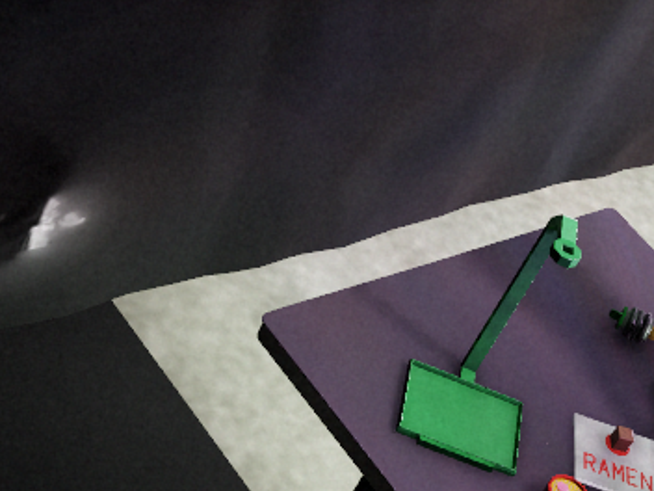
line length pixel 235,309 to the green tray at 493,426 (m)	1.16
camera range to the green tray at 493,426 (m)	1.68
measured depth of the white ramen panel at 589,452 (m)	1.70
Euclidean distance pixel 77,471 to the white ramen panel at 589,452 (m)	0.98
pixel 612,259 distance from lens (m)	1.97
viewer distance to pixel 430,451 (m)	1.62
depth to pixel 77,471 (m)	2.42
